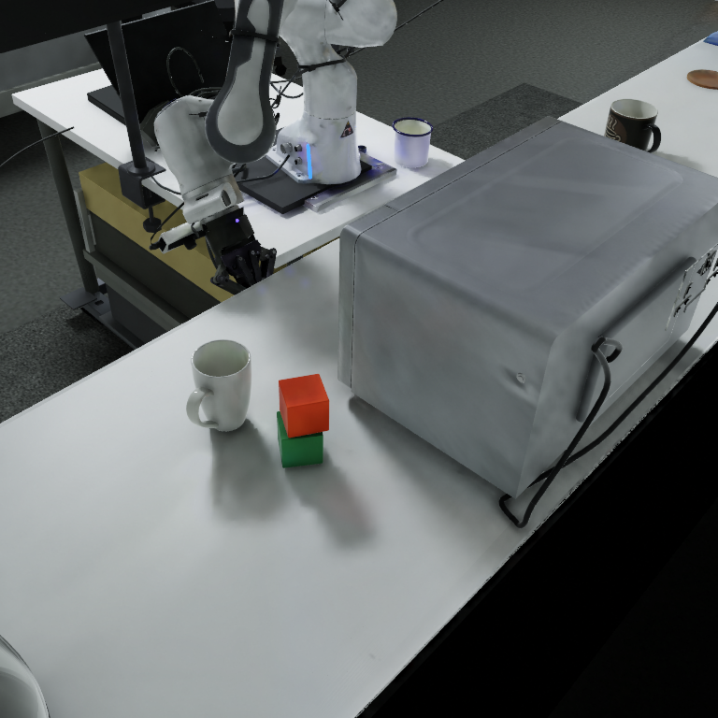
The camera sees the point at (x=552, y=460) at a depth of 98.0 centimetres.
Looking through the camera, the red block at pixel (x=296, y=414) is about 94.0 centimetres away.
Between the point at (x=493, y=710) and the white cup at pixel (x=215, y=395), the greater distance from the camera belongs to the point at (x=493, y=710).
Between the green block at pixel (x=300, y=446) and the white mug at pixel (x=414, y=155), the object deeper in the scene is the white mug.
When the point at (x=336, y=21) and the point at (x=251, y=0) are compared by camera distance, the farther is the point at (x=336, y=21).
